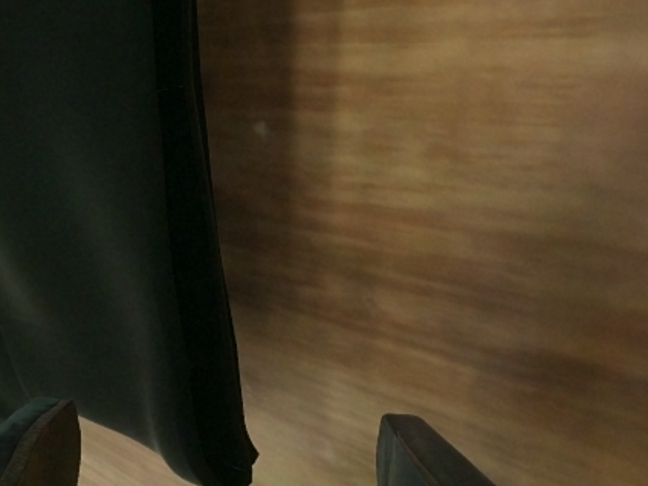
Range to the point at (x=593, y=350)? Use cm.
Approximately 14 cm
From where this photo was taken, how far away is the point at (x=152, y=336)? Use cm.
Approximately 16 cm
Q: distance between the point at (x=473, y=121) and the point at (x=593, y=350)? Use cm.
Approximately 4 cm
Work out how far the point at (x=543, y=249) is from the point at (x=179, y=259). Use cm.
Approximately 6 cm
